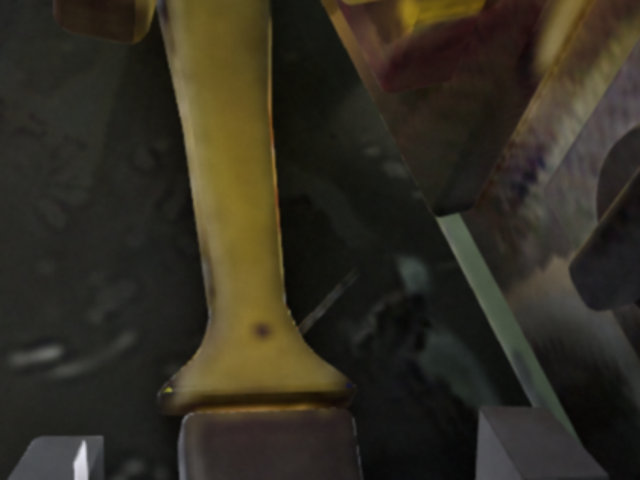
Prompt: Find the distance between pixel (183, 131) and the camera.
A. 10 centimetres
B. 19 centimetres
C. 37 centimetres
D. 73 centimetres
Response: B

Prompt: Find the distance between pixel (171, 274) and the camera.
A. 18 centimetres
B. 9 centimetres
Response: A

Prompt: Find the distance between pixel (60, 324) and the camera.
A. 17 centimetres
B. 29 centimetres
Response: A

